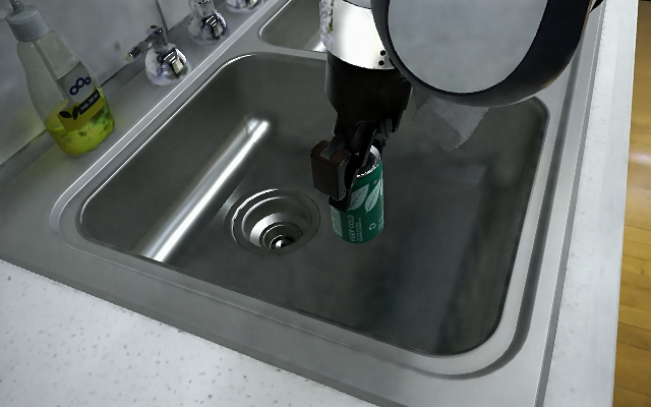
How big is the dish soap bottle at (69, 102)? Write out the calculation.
Real span ≈ 12.6 cm
Edge pixels: (38, 39), (93, 149)
Span in the image = √((93 − 38)² + (149 − 39)²) = 123 px
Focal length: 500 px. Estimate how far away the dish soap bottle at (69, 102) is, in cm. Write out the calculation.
Distance from the camera = focal length × real span ÷ span in the image = 500 × 12.6 ÷ 123 = 51.2 cm
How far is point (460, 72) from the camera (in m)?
0.225
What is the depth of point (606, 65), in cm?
59.4
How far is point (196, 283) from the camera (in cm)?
43.7
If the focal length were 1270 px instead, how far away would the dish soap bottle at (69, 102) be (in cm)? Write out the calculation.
Distance from the camera = focal length × real span ÷ span in the image = 1270 × 12.6 ÷ 123 = 130.1 cm
